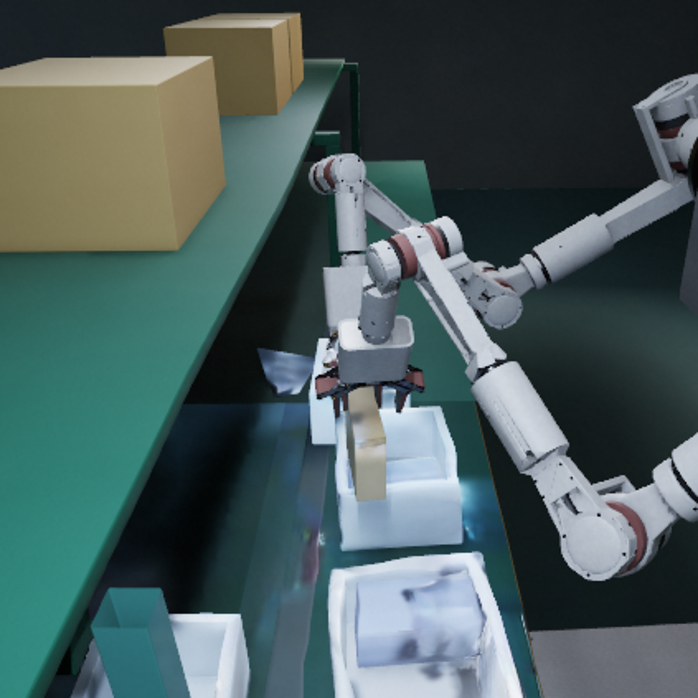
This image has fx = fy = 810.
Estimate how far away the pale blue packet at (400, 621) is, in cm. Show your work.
True size: about 16.0 cm
Edges: (354, 625), (483, 615)
Size in the image = sqrt((483 - 354)^2 + (625 - 615)^2) = 129 px
Depth = focal length * true size / size in the image = 810 * 16.0 / 129 = 100.5 cm
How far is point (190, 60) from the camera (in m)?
1.34
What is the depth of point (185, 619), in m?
0.99
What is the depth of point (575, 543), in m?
0.74
